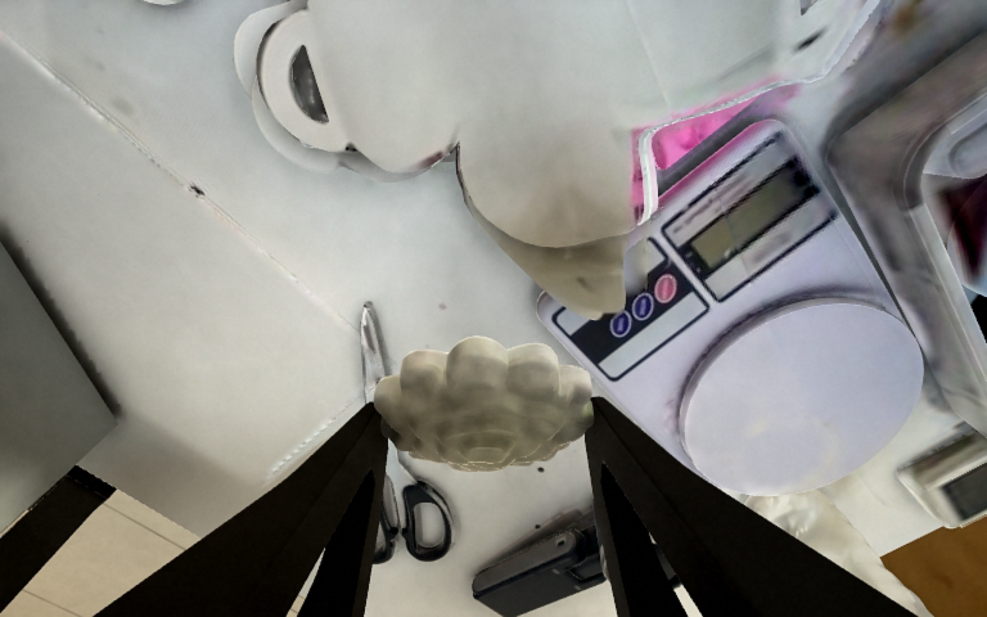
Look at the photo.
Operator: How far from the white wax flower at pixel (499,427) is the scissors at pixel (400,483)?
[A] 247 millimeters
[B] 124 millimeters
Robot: [A]
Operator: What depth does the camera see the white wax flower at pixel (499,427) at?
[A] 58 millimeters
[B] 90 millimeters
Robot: [B]
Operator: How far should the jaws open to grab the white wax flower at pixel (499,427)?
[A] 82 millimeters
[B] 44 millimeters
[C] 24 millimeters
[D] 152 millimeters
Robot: [B]
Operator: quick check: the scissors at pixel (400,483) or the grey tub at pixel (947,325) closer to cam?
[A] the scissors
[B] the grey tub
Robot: [B]
